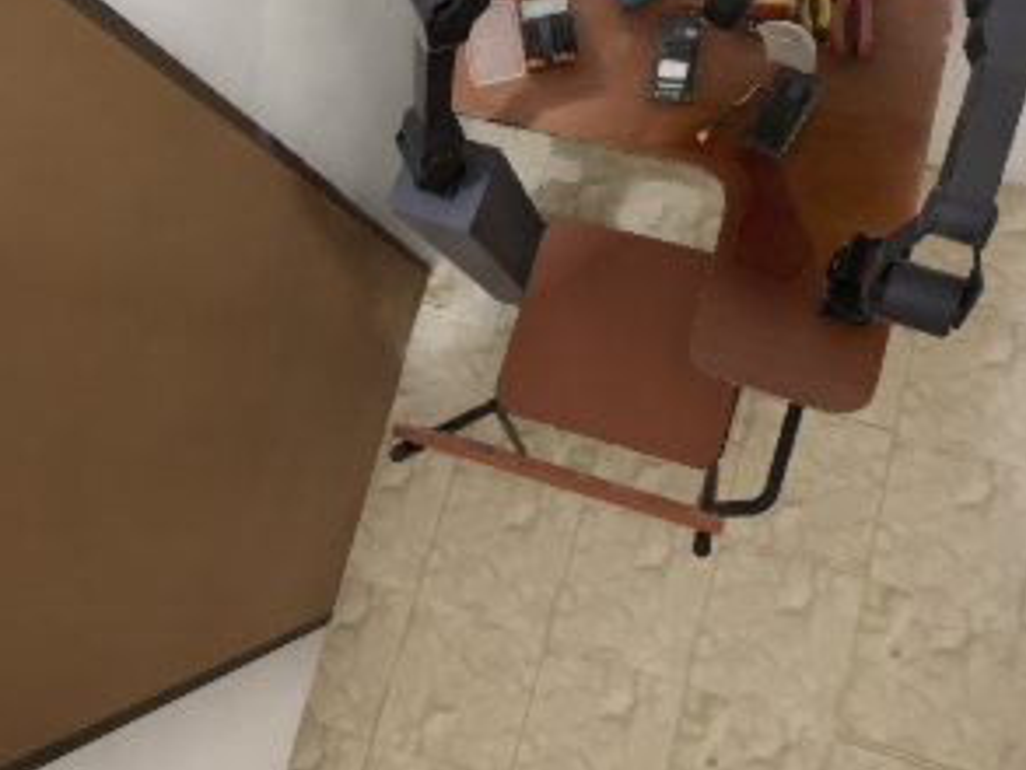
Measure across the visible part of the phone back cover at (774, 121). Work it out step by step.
Actual size: about 13.8 cm
Edge pixels: (757, 150), (803, 73)
Size in pixels = sqrt((803 - 757)^2 + (150 - 73)^2) = 90 px
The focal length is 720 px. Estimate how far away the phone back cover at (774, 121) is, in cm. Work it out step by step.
Depth = focal length * actual size / size in pixels = 720 * 13.8 / 90 = 110.4 cm
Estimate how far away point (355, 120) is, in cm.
129.4
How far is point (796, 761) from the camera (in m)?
1.47
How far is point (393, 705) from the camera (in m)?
1.58
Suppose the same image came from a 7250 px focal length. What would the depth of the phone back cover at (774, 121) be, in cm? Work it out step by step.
Depth = focal length * actual size / size in pixels = 7250 * 13.8 / 90 = 1111.7 cm
